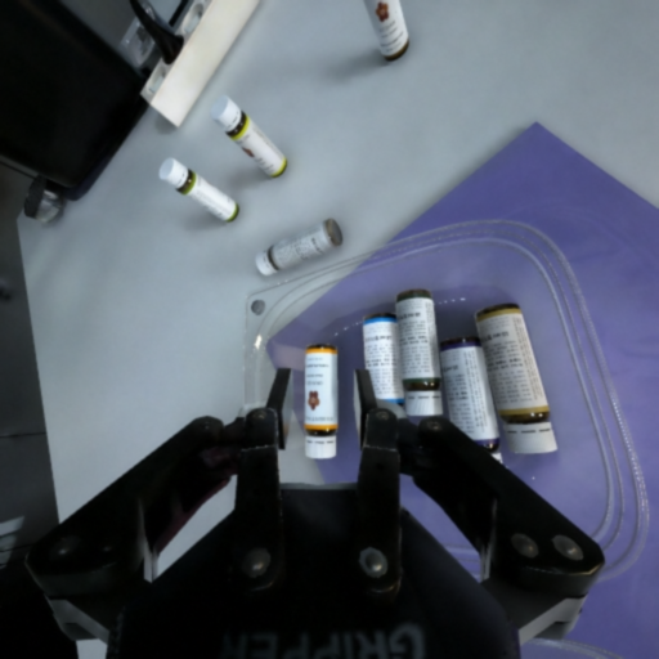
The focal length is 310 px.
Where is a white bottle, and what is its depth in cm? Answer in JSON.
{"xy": [510, 395], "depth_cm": 16.1}
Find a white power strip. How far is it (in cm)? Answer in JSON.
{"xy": [211, 19], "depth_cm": 37.3}
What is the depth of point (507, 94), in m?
0.218
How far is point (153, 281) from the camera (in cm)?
39.0
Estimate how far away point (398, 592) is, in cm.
6.7
